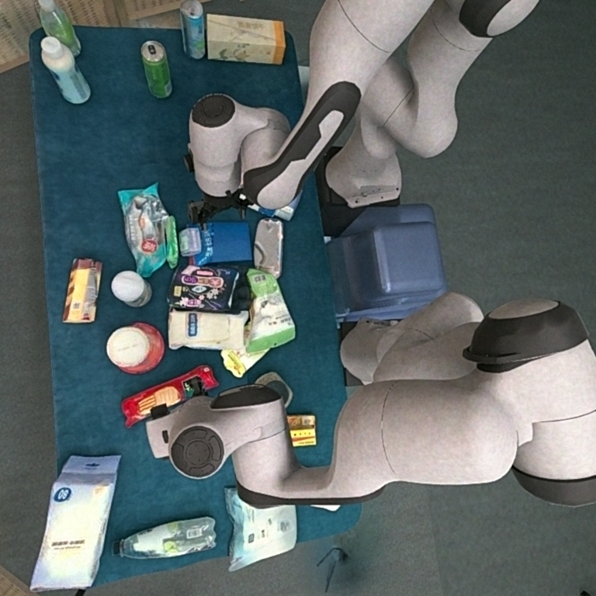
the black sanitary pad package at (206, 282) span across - 4.3 inches.
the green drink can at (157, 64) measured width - 2.3 inches.
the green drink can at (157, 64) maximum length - 5.5 inches.
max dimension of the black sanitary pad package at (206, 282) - 6.0 inches.
